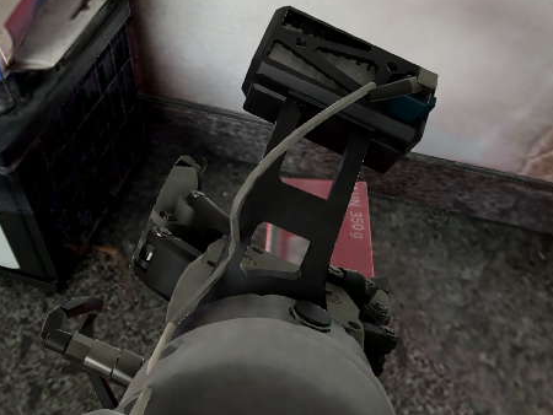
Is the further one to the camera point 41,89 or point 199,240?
point 41,89

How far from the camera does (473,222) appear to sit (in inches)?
20.63

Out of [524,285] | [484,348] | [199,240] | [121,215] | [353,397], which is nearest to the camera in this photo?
[353,397]

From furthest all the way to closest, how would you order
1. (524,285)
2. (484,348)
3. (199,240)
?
(524,285) > (484,348) > (199,240)

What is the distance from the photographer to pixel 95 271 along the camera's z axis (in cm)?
48.4

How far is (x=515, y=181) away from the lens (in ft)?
1.60

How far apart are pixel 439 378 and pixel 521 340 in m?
0.07

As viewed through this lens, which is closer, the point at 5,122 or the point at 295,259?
the point at 5,122

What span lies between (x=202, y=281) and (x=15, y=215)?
0.726 feet

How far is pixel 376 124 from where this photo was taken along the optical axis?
226mm

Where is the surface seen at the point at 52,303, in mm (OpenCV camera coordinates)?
(-163, 70, 465)

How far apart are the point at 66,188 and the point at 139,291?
9.2 centimetres

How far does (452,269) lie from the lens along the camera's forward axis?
49.4 cm

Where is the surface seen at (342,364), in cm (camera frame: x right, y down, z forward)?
(1.7, 4.1, 17.1)

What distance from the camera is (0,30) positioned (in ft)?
1.10

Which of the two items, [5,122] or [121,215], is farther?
[121,215]

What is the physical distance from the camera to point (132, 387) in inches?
6.68

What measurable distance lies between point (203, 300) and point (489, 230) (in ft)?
1.21

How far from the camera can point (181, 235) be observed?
0.30 metres

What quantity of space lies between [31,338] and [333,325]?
32.0 centimetres

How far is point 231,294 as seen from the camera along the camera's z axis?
0.21 meters

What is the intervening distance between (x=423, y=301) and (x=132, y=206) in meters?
0.24

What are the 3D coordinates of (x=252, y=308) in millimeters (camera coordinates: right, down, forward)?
(-7, 30, 189)
